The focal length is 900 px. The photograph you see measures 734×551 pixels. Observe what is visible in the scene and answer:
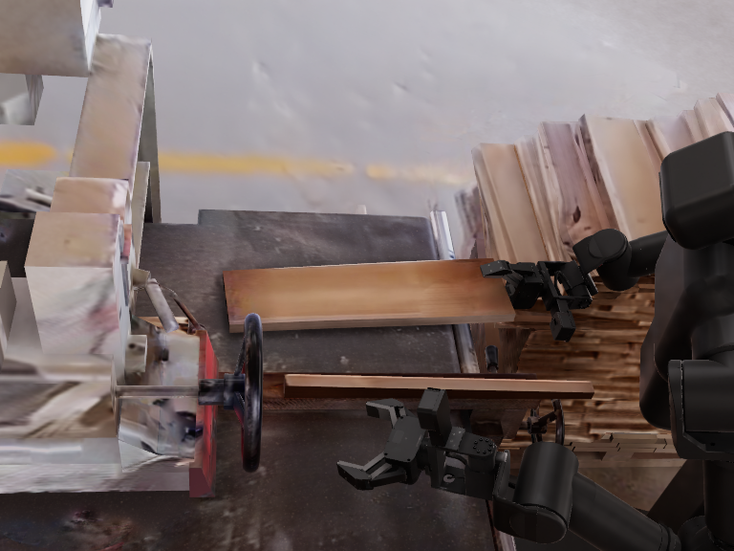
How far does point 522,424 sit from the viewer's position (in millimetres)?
1658

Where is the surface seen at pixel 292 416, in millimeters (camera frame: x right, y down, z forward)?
(-124, 236, 1508)

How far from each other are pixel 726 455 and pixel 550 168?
1.165m

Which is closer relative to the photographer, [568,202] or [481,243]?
[568,202]

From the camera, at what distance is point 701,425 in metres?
1.080

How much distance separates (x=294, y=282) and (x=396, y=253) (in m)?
0.233

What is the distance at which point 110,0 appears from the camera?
5.438 ft

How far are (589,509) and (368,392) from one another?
430 millimetres

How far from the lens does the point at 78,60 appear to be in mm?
1548

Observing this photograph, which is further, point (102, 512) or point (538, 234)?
point (538, 234)

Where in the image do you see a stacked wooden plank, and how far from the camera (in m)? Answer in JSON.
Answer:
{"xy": [552, 194], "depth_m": 2.108}

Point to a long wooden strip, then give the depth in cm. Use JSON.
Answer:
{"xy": [320, 382], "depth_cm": 148.2}

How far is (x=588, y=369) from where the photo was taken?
6.955 ft

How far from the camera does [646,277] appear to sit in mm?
1926

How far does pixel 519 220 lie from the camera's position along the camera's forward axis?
2.121 metres

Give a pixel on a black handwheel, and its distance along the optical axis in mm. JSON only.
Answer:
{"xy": [246, 401], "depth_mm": 1193}

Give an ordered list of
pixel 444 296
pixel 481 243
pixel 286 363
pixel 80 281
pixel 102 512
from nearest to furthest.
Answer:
pixel 80 281, pixel 102 512, pixel 286 363, pixel 444 296, pixel 481 243

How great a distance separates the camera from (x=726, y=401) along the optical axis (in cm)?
105.8

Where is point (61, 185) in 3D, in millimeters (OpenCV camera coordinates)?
(-439, -130, 1296)

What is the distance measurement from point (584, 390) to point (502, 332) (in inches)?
28.70
